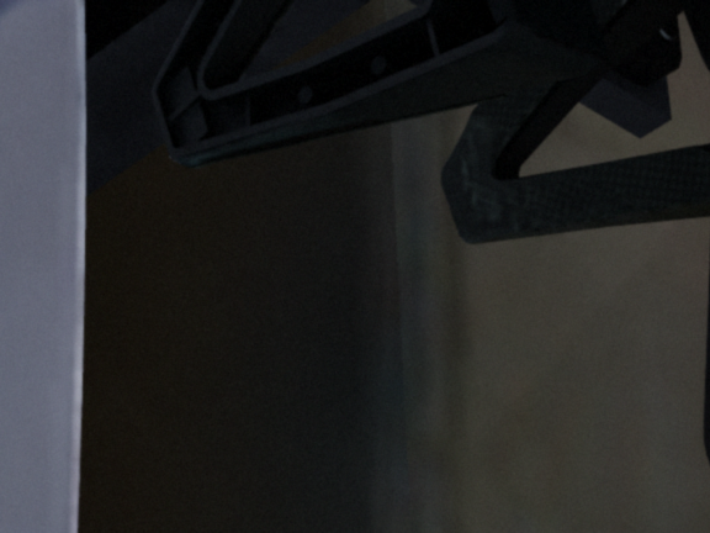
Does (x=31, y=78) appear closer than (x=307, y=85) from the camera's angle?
No

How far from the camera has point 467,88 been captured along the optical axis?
443 mm

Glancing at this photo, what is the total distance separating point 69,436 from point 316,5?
15.41 inches

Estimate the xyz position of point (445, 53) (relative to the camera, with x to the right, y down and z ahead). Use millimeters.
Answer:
(12, -28, 432)

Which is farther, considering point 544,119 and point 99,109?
point 99,109

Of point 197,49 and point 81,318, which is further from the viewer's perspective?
point 81,318

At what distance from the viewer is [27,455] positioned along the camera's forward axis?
53.1 centimetres

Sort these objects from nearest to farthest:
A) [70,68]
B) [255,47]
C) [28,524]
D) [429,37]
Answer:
[429,37] < [255,47] < [28,524] < [70,68]

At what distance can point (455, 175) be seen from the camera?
540 mm

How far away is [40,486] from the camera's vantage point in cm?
52.5

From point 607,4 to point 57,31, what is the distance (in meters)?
0.11

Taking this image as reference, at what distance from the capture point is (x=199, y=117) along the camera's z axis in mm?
482

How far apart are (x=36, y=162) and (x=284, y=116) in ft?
0.36

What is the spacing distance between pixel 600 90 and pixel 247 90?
0.44m

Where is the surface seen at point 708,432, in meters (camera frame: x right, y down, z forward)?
(0.046, 0.022, 0.421)

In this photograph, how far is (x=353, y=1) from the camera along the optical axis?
0.90 meters

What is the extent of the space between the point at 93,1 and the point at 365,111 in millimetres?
481

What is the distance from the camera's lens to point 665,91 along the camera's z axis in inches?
36.31

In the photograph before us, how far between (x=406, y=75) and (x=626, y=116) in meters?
0.48

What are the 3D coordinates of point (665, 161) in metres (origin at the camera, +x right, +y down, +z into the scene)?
(0.049, -0.017, 0.513)

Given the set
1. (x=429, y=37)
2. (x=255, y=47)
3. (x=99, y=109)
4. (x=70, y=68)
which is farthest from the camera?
(x=99, y=109)

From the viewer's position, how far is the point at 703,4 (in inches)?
17.87

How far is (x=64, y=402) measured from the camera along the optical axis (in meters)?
0.53
